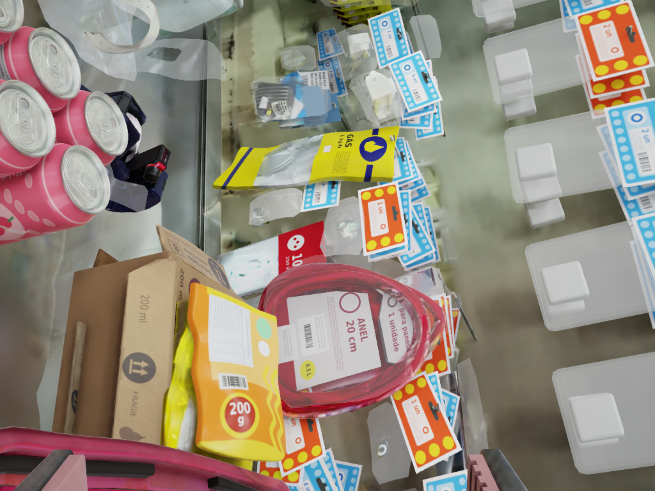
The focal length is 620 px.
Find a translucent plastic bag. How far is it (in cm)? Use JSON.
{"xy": [100, 34], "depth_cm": 67.1}
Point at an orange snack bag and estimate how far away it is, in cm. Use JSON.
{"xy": [233, 401], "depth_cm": 57.0}
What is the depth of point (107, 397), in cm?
59.4
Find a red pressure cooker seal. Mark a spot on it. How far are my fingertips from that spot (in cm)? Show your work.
Where the fingertips would meet: pixel (281, 458), depth ≈ 15.0 cm
Red pressure cooker seal: pixel (335, 337), depth ≈ 71.8 cm
Ahead = object depth - fingertip depth = 71.8 - 15.0 = 56.8 cm
Right of the fingertips ≈ 2.0 cm
Down from the fingertips ≈ 5.5 cm
Straight-line distance = sqrt(ahead^2 + right^2 + down^2) = sqrt(56.8^2 + 2.0^2 + 5.5^2) = 57.1 cm
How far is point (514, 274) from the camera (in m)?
0.877
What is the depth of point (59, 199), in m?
0.459
